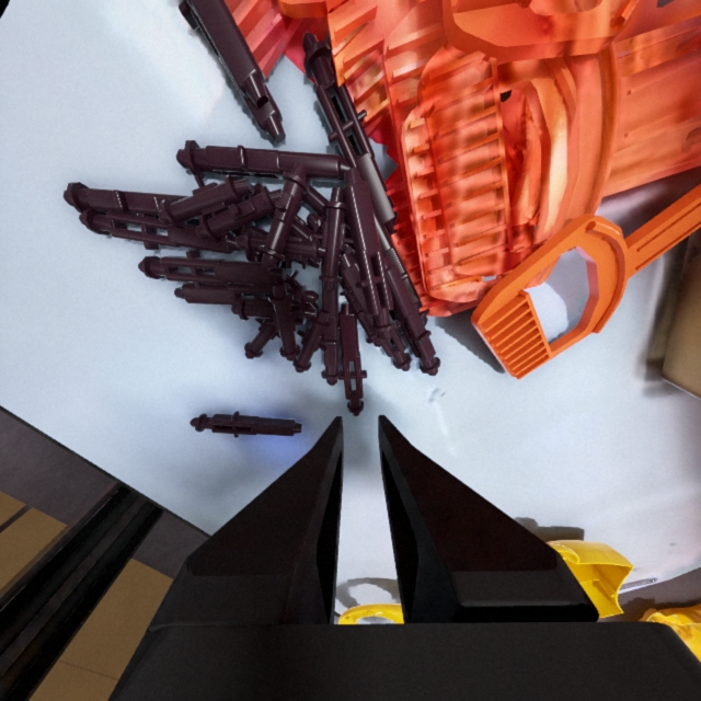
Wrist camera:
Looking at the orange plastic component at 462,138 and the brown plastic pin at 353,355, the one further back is the brown plastic pin.
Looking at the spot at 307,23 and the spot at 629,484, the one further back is the spot at 629,484.
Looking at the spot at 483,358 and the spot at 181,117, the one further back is the spot at 483,358.
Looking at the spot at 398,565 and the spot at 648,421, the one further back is the spot at 648,421.
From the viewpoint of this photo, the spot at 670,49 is 72 millimeters away.
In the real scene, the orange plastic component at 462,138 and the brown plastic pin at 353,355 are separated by 87 millimeters, point to point.
